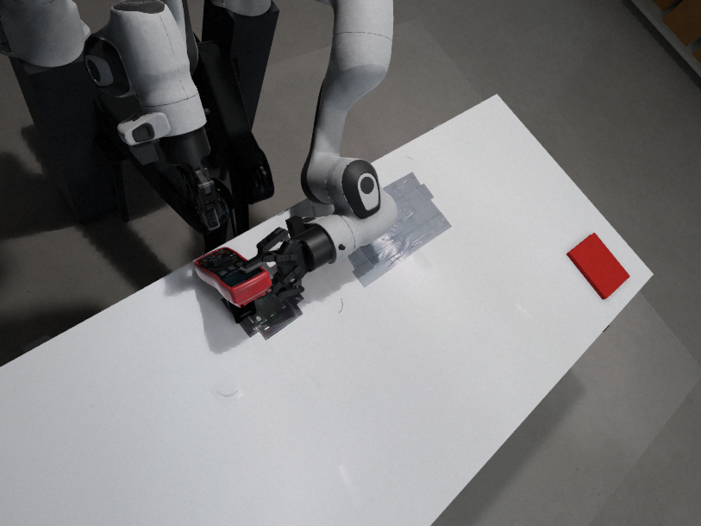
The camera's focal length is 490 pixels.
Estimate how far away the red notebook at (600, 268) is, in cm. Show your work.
Physical span ≈ 15.0 cm
Opposite edges: (580, 242), (616, 288)
Span in the image = √((616 - 580)² + (288 - 242)²) = 58 px
Depth = focal length × physical span / span in the image = 490 × 15.0 / 58 = 126.7 cm
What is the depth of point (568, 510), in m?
1.753
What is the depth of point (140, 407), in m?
0.841
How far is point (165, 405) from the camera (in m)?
0.854
